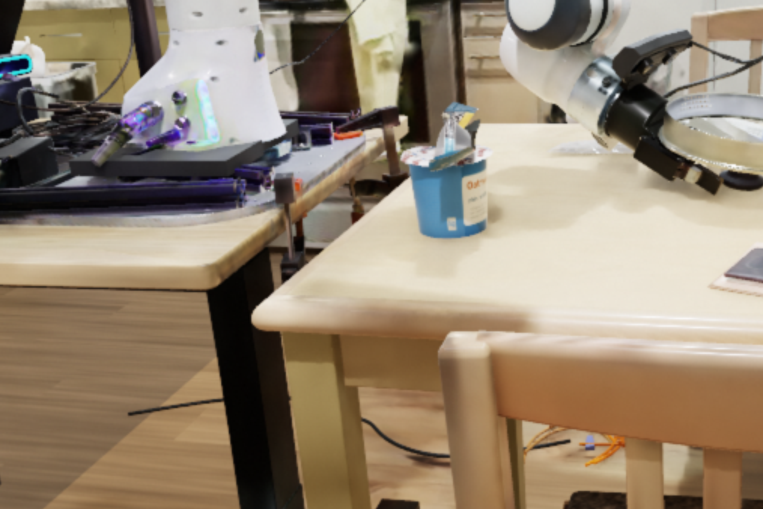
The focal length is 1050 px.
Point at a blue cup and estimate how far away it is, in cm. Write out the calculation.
Location: (444, 192)
Edges: (414, 192), (487, 190)
Size in pixels = √((487 − 414)² + (192 − 190)²) = 73 px
True size ≈ 7.7 cm
Depth = focal length × true size / size in pixels = 1050 × 7.7 / 73 = 110.8 cm
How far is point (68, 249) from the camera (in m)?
1.091
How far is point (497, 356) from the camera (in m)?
0.612
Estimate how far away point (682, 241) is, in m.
1.058
